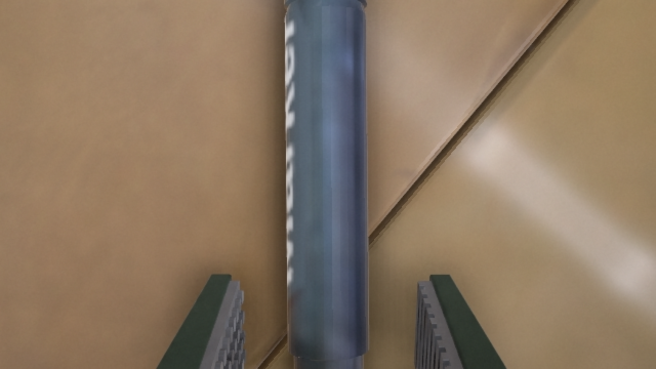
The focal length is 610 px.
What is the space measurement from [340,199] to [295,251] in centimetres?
1.6

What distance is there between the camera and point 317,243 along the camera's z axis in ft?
0.448

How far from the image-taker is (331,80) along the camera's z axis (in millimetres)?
136

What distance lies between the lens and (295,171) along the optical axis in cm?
14.0

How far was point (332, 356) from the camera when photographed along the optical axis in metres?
0.136

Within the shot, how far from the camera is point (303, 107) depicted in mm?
138

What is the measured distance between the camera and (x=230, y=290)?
0.134 meters

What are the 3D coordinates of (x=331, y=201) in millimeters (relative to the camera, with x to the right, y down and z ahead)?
(1, 4, 136)

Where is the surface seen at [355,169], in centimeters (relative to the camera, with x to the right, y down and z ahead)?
(0.6, -0.3, 13.9)

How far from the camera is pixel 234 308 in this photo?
0.426 feet

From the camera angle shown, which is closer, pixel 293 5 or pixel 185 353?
pixel 185 353

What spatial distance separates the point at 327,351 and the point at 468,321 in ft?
0.112

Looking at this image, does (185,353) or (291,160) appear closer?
(185,353)

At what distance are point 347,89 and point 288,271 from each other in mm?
45

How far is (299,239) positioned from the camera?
13.9cm
